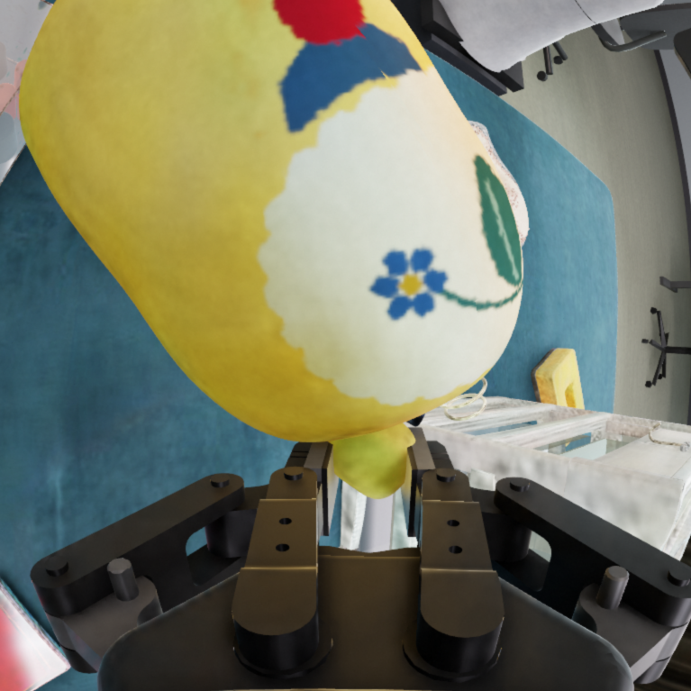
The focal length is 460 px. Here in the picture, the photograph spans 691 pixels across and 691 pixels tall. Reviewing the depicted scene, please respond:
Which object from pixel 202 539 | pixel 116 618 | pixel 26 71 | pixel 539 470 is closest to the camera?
pixel 116 618

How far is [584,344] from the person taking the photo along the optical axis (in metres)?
0.610

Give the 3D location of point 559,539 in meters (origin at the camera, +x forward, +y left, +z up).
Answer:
(0.084, -0.046, -0.041)

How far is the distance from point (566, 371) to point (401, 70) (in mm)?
502

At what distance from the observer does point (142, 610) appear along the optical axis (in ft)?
0.228

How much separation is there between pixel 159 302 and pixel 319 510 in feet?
0.219

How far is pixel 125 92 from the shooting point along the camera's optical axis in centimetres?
8.3

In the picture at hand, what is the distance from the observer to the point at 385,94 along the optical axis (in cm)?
8.1

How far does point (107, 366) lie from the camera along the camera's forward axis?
243mm

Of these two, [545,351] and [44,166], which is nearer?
[44,166]

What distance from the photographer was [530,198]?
51.5cm

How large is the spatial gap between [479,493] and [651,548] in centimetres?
4.9

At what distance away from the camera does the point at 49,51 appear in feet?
0.267

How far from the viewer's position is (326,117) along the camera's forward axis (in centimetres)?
7.9

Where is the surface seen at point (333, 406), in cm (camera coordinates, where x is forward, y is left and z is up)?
(10.6, 0.3, -1.4)

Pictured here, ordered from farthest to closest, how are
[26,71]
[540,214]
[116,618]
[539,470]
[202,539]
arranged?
[540,214] → [202,539] → [539,470] → [26,71] → [116,618]

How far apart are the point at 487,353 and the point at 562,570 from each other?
0.172 feet

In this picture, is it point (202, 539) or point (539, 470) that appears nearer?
point (539, 470)

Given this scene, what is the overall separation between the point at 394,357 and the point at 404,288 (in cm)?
1.5

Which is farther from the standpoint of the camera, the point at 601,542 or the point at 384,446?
the point at 384,446

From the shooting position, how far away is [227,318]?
3.82 inches

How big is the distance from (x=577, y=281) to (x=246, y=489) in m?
0.615

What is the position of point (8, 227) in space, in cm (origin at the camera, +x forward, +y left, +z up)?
(20.5, 19.0, 7.1)
